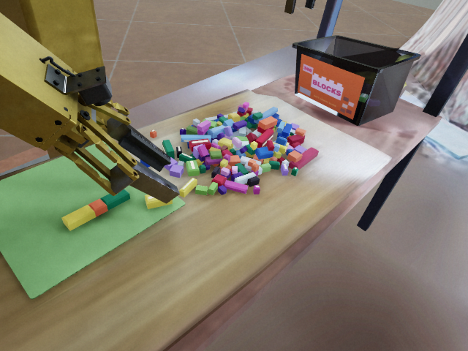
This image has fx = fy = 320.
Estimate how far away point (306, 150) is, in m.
0.526
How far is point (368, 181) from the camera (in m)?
0.510
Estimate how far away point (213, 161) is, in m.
0.472
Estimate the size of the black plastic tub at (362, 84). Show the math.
Real size ≈ 22.8 cm
Edge pixels: (296, 68), (401, 92)
Size in pixels = √((401 - 296)² + (92 - 68)²) = 108 px
